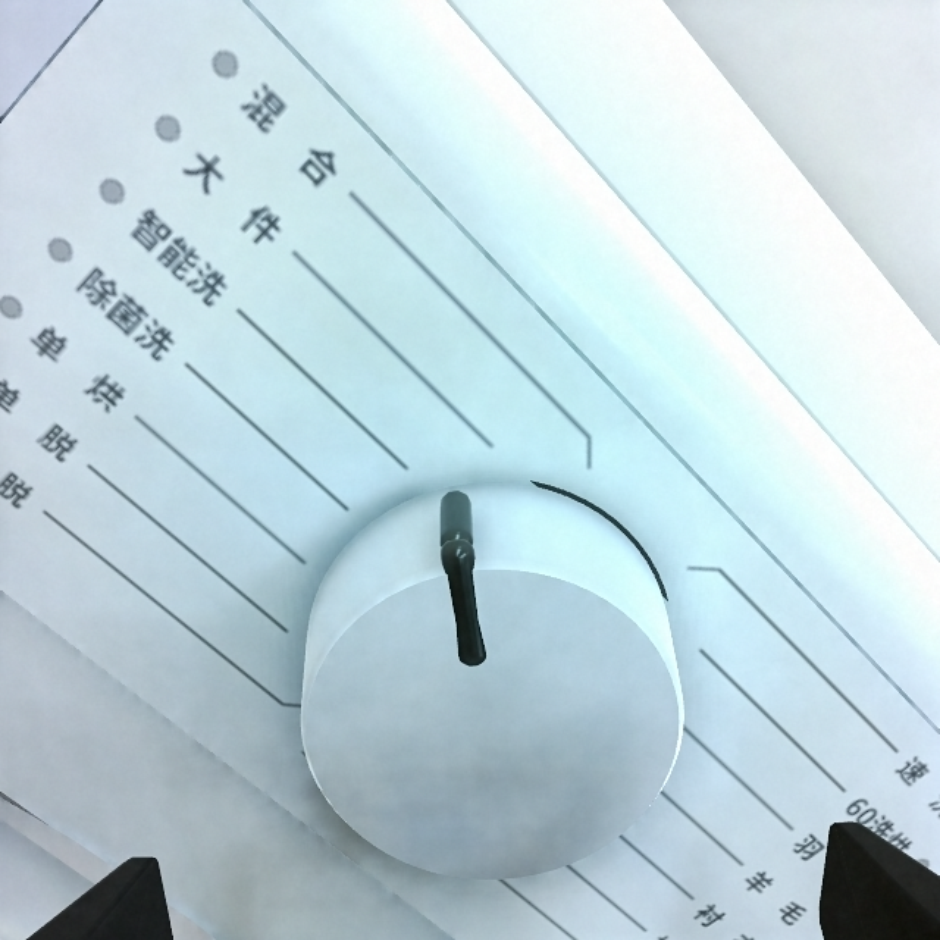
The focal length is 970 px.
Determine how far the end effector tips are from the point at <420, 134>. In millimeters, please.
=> 90
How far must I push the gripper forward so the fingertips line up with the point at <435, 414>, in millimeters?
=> 44
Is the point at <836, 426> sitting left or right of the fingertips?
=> right
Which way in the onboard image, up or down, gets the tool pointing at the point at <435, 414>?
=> up
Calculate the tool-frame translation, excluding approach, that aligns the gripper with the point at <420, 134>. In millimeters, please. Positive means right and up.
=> [-9, 77]
